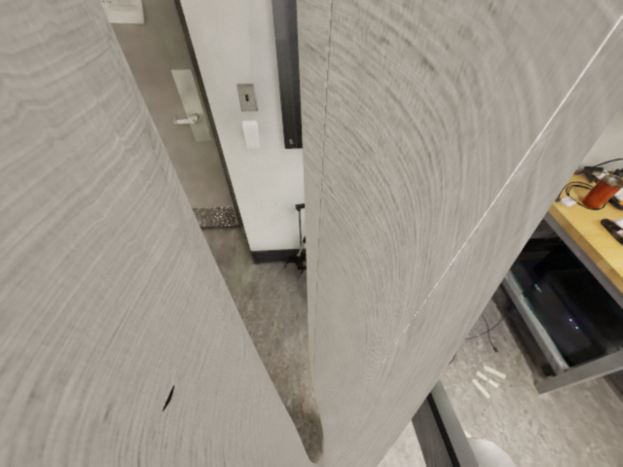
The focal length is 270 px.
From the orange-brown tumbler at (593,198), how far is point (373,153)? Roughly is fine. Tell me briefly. 177 centimeters or so.
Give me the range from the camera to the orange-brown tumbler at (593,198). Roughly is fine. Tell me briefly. The camera is 128 centimeters from the orange-brown tumbler at (593,198).
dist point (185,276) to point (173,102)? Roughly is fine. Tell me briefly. approx 175 centimeters
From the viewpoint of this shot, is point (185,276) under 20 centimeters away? Yes.
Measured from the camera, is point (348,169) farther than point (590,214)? No.
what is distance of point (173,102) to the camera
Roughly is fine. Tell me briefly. Looks like 151 centimeters.
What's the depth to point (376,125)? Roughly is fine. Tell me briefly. Its depth is about 9 centimeters.
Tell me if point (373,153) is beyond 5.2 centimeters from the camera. Yes.
